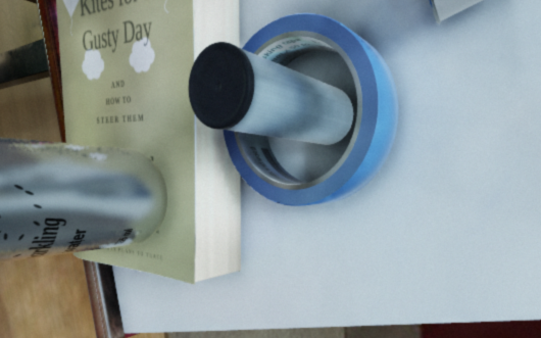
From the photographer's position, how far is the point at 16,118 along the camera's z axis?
4.526 ft

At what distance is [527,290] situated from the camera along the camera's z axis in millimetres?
152

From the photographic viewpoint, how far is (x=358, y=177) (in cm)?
18.5

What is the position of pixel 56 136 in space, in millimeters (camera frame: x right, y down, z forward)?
(-565, -76, 1243)

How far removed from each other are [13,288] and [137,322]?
133.3cm

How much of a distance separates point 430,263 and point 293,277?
8.4cm

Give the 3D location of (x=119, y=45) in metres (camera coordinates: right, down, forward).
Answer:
(-0.086, -0.072, 0.275)

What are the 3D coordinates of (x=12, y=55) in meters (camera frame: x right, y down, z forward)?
(-0.589, -0.256, 1.118)

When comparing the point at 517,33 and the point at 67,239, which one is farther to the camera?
the point at 67,239

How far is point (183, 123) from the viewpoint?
0.239 metres

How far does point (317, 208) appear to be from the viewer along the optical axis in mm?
222

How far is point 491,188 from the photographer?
164mm

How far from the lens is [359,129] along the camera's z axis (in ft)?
0.588

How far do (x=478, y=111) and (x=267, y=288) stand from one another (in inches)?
6.16

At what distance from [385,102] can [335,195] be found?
0.049m

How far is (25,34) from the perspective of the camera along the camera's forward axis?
52.60 inches

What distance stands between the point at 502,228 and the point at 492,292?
0.030 metres

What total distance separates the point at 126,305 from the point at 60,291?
1.060 meters

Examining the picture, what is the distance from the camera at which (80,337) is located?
1189 millimetres

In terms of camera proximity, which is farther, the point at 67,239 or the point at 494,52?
the point at 67,239
